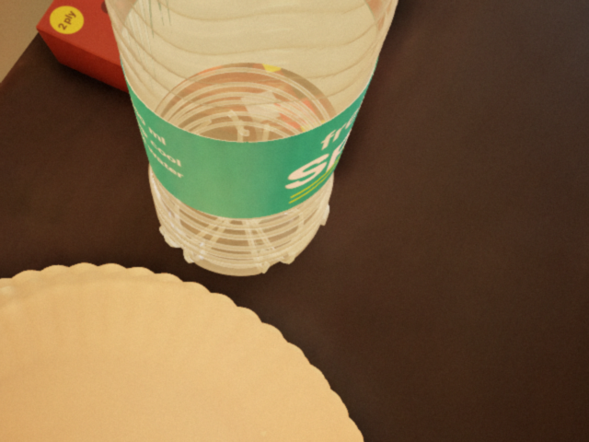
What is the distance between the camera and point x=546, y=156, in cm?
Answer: 28.1
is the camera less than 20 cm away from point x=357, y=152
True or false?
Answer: false
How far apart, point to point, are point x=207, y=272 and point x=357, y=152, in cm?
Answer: 8.7
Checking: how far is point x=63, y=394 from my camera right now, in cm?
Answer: 21.5
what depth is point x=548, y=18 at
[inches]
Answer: 12.2
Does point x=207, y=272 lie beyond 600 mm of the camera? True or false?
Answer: false
